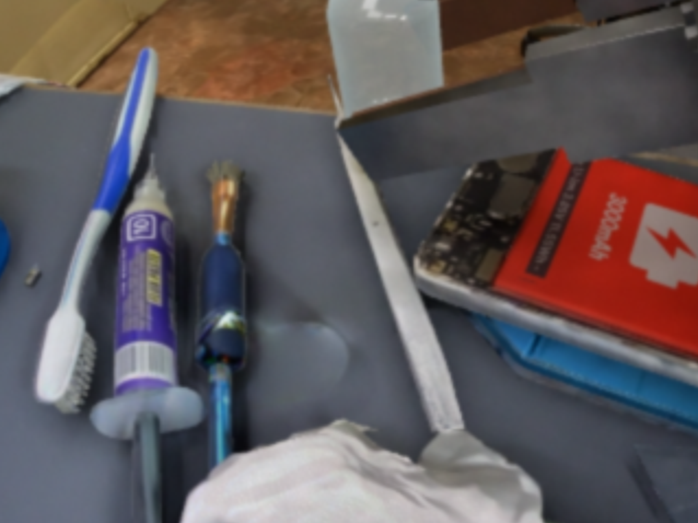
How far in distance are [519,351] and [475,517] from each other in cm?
5.7

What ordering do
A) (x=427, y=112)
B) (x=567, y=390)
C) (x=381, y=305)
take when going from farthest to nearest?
(x=381, y=305) → (x=567, y=390) → (x=427, y=112)

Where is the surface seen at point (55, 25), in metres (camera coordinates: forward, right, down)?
(1.552, -0.791, -0.614)

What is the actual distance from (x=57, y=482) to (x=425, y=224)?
5.68 inches

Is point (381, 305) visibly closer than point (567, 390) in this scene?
No

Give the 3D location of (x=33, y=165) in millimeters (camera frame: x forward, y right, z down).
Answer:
(273, -144, -42)

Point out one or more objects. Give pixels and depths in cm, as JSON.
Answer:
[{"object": "light blue holder", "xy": [642, 390], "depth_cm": 16.2}, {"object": "purple syringe", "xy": [138, 390], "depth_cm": 16.8}]

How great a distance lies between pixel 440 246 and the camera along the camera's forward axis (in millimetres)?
193

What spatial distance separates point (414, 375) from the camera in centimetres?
18.0

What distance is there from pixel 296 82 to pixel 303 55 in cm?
11.9

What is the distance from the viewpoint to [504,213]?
7.73 inches

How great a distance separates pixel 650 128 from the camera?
0.367ft

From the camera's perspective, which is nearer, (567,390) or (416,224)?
(567,390)

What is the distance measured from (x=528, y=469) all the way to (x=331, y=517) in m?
0.07

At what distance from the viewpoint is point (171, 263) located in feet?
0.68

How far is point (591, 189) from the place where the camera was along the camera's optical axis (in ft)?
0.65

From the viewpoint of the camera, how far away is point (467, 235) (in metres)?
0.20

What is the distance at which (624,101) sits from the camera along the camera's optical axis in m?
0.11
